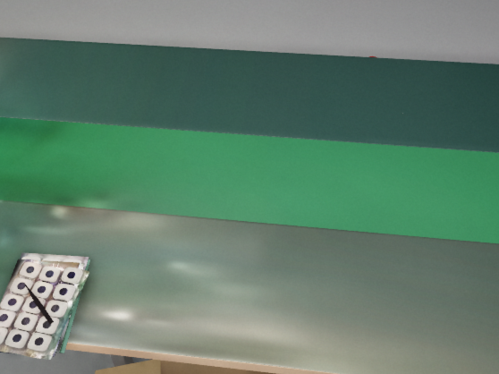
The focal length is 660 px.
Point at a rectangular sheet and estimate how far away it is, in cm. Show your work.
Position in the image: (21, 335)
Endpoints: (14, 353), (53, 261)
Span in the image = √((53 - 14)² + (353 - 261)²) = 100 px
Physical span ≈ 21.9 cm
Depth = focal length × physical span / span in the image = 660 × 21.9 / 100 = 144.5 cm
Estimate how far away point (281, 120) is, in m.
1.825
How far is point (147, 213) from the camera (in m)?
1.628
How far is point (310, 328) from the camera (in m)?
1.397
